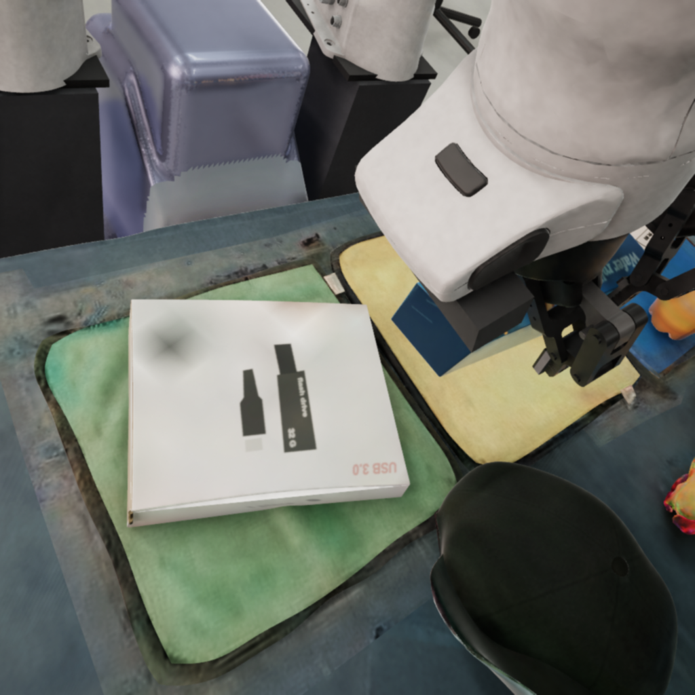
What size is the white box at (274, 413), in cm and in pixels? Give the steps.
Physical span ≈ 20.1 cm
Endpoints: (128, 413), (392, 413)
Span in pixels = 392 - 128 = 264 px
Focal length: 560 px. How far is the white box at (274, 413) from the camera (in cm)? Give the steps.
Depth = focal length × physical span / span in pixels = 560 × 20.1 / 264 = 42.6 cm
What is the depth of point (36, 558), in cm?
35.9
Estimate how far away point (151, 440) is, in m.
0.385
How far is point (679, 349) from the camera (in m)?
0.694
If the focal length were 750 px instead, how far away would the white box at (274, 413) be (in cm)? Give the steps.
Depth = focal length × physical span / span in pixels = 750 × 20.1 / 264 = 57.1 cm
